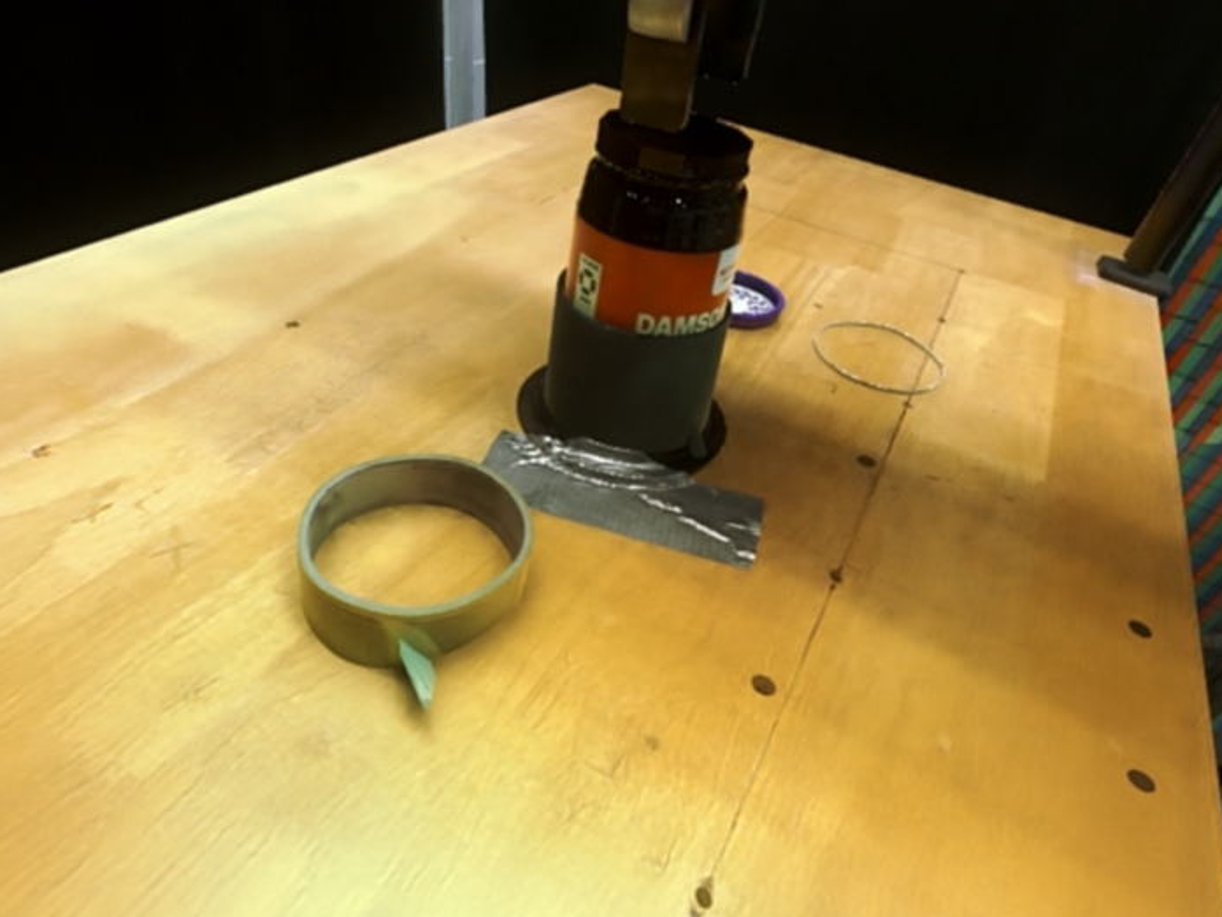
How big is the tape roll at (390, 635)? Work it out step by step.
Actual size ~ 9.0 cm
Edges: (346, 661), (468, 458)
Size in pixels = sqrt((468 - 346)**2 + (661 - 458)**2) = 237 px
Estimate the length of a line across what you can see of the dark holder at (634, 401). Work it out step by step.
Actual size ~ 7.7 cm
Edges: (549, 346), (714, 387)
Size in pixels = sqrt((714 - 549)**2 + (387 - 346)**2) = 170 px
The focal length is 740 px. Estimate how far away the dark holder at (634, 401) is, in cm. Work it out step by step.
Depth = focal length * actual size / size in pixels = 740 * 7.7 / 170 = 33.5 cm
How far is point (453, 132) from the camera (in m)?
0.67
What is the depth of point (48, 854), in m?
0.19
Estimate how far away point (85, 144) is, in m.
0.66
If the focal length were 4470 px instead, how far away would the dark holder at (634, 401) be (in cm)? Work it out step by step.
Depth = focal length * actual size / size in pixels = 4470 * 7.7 / 170 = 202.5 cm
